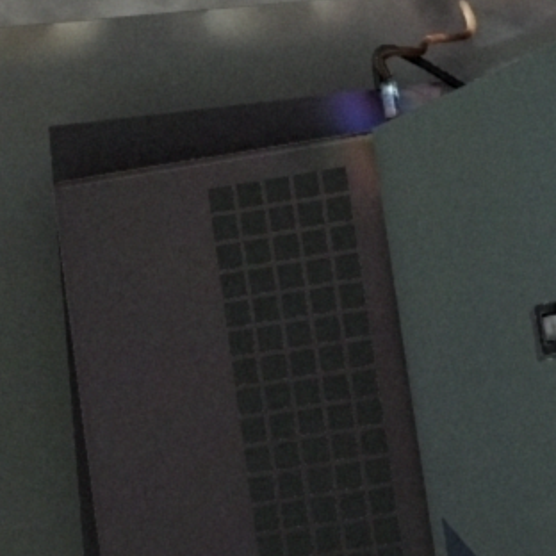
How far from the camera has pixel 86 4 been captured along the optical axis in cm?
290.2

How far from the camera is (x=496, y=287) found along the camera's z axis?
1.646m

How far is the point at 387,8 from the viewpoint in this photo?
6.281ft

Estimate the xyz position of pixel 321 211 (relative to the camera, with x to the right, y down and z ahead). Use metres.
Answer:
(0.028, -0.043, 1.770)

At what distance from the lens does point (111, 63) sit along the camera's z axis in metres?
1.940

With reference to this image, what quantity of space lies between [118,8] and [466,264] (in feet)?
4.214

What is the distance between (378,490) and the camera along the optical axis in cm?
174.8

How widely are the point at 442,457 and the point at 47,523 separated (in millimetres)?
334

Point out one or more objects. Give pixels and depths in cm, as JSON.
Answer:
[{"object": "laptop", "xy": [380, 332], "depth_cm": 175.8}]

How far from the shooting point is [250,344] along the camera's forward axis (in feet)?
5.802

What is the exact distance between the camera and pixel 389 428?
1751 millimetres

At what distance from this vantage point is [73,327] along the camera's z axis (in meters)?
1.788

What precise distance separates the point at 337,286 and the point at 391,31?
0.235m

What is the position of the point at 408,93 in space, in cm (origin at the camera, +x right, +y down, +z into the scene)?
(8.7, -12.3, 181.3)
